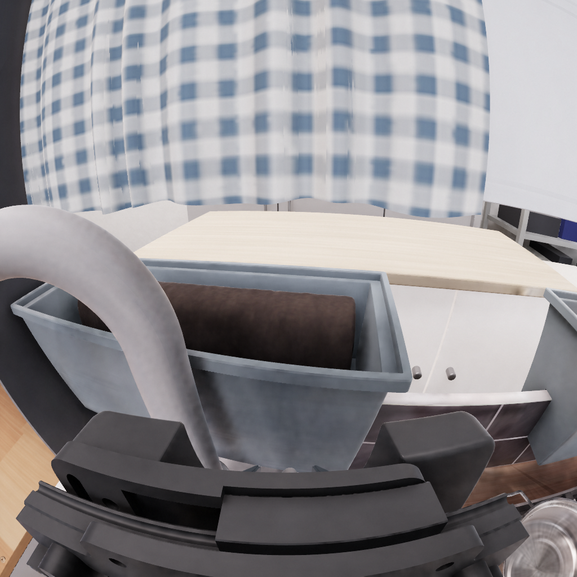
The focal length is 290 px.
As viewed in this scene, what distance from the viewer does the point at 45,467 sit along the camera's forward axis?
0.176 metres

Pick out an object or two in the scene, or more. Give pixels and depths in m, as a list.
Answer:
- faucet (78,248): 0.067 m

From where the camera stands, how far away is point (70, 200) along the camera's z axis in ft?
0.437

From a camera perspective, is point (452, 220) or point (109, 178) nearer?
point (109, 178)

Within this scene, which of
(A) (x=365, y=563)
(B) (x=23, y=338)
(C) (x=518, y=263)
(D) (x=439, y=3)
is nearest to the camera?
(A) (x=365, y=563)

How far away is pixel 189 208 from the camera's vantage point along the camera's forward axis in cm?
123.0

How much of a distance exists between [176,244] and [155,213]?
145.9 cm

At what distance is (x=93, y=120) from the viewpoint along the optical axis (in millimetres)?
108

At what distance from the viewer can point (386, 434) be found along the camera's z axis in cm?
4.3

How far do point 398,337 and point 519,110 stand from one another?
12.1 cm

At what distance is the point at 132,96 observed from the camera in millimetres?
101

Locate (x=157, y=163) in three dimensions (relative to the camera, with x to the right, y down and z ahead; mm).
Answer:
(-64, -61, 122)

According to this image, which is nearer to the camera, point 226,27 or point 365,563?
point 365,563

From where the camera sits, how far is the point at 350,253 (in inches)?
19.98

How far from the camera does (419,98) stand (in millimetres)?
84

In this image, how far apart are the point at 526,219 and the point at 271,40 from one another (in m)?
1.392

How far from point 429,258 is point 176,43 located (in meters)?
0.506

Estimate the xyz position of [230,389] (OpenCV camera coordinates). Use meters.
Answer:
(-0.027, 0.046, 0.125)
